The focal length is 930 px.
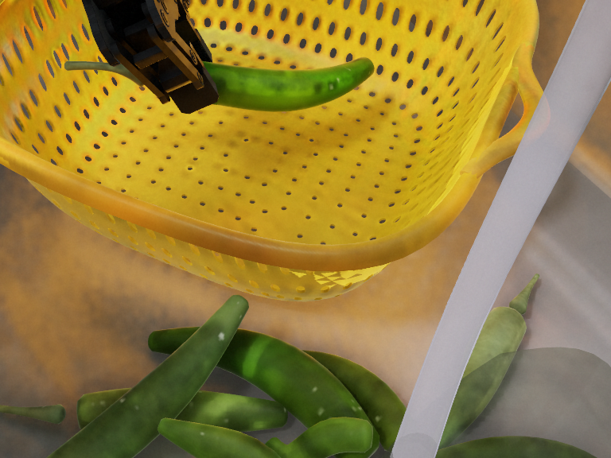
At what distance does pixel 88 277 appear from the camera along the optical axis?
0.412 m

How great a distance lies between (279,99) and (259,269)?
0.093m

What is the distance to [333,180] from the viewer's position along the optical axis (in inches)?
17.89

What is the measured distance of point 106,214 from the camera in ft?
1.179

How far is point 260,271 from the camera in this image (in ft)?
1.157

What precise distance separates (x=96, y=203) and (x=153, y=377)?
0.068m

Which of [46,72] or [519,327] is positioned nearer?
[519,327]

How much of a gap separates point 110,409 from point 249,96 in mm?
147

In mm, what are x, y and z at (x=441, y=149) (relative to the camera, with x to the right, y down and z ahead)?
(66, -38, 446)

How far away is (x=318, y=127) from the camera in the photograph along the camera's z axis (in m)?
0.477

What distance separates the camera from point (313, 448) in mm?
341

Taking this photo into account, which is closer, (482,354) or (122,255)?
(482,354)

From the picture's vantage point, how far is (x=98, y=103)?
48.4cm

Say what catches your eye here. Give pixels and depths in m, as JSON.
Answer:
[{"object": "green pepper", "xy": [262, 83], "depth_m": 0.404}]

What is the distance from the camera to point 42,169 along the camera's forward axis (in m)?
0.336

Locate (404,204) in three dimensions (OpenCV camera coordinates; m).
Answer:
(0.047, -0.011, 0.436)

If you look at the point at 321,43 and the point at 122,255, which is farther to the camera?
the point at 321,43

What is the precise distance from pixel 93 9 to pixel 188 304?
138mm
